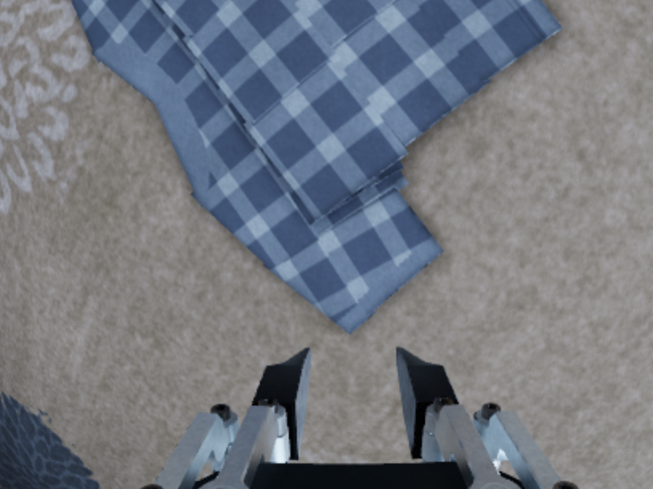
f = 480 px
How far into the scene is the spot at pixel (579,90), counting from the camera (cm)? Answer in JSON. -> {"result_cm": 27.7}
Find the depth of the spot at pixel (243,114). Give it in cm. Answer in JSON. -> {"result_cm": 32.8}
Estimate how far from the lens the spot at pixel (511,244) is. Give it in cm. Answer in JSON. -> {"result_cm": 31.6}
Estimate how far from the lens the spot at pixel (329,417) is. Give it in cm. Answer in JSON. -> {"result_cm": 39.2}
